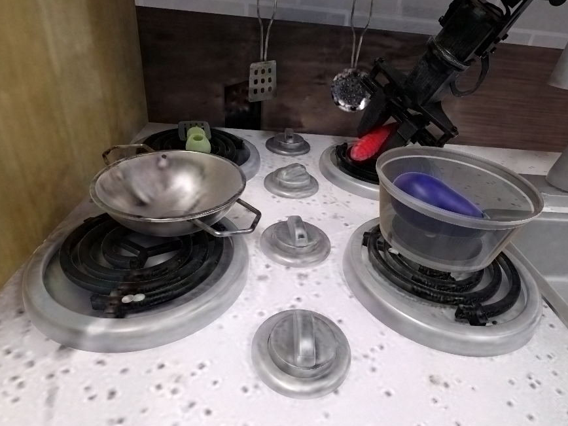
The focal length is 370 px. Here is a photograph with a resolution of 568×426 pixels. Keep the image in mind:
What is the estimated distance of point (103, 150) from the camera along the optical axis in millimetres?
346

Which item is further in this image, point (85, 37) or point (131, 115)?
point (131, 115)

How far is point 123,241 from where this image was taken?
253 millimetres

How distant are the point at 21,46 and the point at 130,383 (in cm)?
20.7

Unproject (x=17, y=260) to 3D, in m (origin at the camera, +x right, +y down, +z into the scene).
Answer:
(-0.168, 0.030, 0.240)

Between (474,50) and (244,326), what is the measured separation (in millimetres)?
257

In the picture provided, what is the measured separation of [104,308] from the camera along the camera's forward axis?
19.9 cm

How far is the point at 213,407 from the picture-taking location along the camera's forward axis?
0.575ft

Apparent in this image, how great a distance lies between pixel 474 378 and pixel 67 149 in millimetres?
313

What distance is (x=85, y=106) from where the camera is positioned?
30.6 centimetres

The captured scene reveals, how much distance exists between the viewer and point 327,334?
7.86 inches

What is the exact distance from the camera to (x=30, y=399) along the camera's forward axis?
173 millimetres

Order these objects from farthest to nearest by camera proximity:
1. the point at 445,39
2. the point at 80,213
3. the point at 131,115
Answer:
the point at 131,115
the point at 80,213
the point at 445,39

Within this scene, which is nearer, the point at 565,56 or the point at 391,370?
the point at 391,370

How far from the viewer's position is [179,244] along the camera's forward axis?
0.838ft

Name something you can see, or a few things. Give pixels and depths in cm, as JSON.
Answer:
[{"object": "green handled spatula", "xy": [201, 137], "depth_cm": 34.5}, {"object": "silver cooking vessel", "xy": [151, 188], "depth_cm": 27.7}, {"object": "stove knob", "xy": [304, 338], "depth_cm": 18.5}, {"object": "hanging skimmer", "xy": [339, 104], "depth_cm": 40.0}, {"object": "clear pot", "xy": [426, 224], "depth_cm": 21.9}]

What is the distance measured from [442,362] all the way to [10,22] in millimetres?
314

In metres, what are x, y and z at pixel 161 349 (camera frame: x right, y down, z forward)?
(-0.064, 0.072, 0.199)
